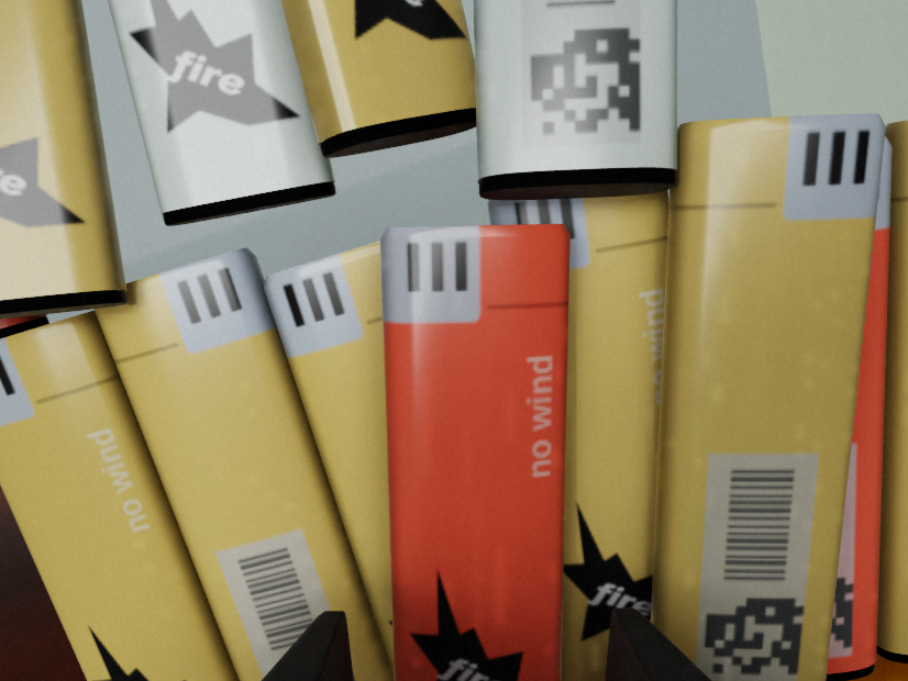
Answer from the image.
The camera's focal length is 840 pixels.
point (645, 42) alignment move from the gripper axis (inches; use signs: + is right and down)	[+0.7, -2.7]
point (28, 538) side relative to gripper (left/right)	left
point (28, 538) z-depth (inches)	5.1
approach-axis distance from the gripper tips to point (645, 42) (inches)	1.2
